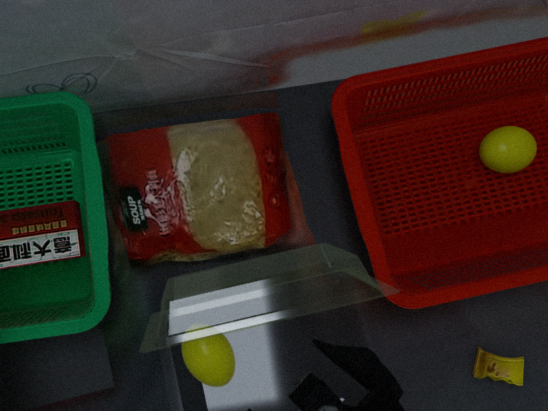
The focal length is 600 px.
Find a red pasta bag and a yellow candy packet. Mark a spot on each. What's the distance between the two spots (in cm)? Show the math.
Red pasta bag: at (178, 194), depth ~ 70.5 cm
Yellow candy packet: at (483, 366), depth ~ 69.0 cm
Offset across the image ~ 40.2 cm
Depth offset = 70.5 - 69.0 = 1.5 cm
Distance = sqrt(offset across the image**2 + depth offset**2) = sqrt(40.2**2 + 1.5**2) = 40.2 cm
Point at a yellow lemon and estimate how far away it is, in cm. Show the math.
Location: (514, 147)
Opposite edges: (508, 126), (508, 172)
Apparent span = 172 - 126 = 46 px
Physical span ~ 5.5 cm
Depth = focal length * physical span / apparent span = 600 * 5.5 / 46 = 71.7 cm
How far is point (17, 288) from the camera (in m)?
0.71
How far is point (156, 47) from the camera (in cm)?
63.0
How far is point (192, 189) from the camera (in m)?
0.70
